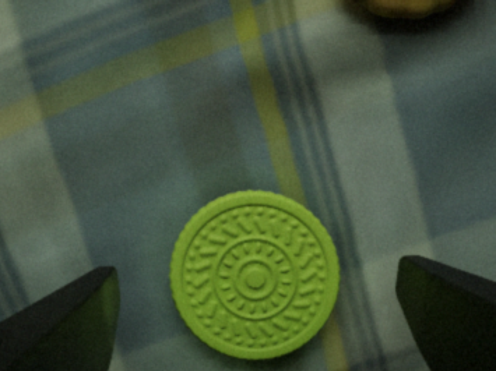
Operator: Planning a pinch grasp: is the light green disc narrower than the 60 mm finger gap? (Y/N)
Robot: Y
